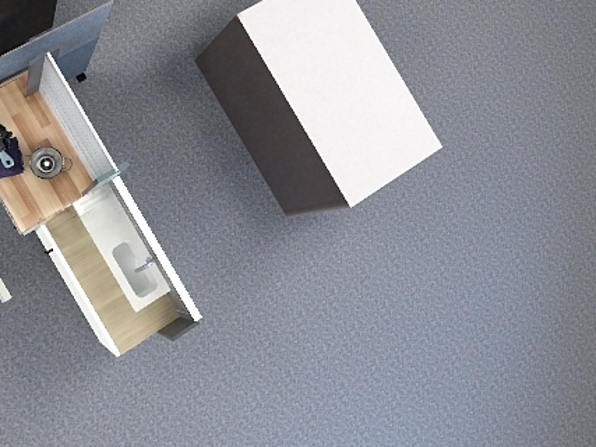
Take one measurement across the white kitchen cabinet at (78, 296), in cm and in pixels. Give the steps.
Actual size ~ 45.5 cm
Edge pixels: (39, 229), (111, 351)
Apparent size = sqrt((111 - 39)**2 + (351 - 229)**2) = 142 px
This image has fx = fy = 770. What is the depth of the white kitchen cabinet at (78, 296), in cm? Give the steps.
Depth = focal length * actual size / apparent size = 770 * 45.5 / 142 = 246.7 cm
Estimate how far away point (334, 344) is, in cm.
300.6
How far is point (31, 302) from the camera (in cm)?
275.9
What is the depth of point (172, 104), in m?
3.001
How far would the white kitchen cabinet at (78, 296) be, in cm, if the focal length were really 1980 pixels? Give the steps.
Depth = focal length * actual size / apparent size = 1980 * 45.5 / 142 = 634.4 cm
